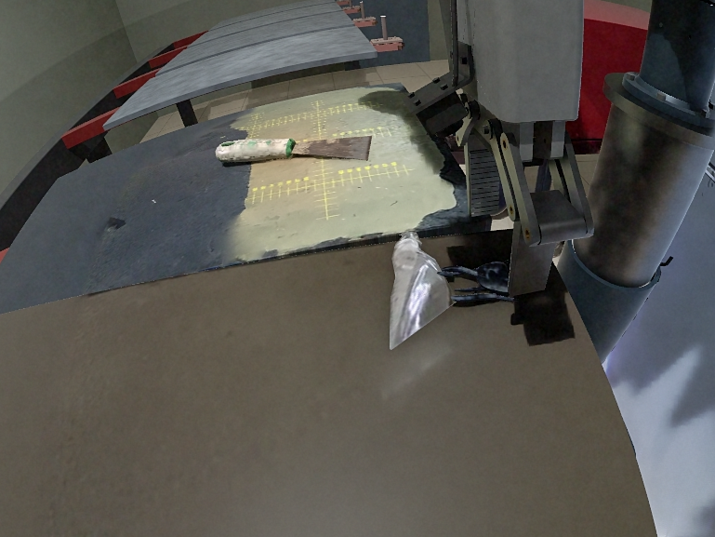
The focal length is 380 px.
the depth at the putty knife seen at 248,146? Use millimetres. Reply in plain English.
It's roughly 496 millimetres from the lens.
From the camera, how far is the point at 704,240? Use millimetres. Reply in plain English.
532 millimetres from the camera.
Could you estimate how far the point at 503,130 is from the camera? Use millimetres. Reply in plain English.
Its depth is about 173 millimetres.
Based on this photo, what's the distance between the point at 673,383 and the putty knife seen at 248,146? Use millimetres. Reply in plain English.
984 millimetres
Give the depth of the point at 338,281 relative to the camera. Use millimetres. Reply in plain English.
About 288 millimetres.
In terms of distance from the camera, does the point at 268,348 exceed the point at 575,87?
Yes.
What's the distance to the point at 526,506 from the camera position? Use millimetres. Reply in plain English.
Roughly 161 millimetres from the viewpoint.
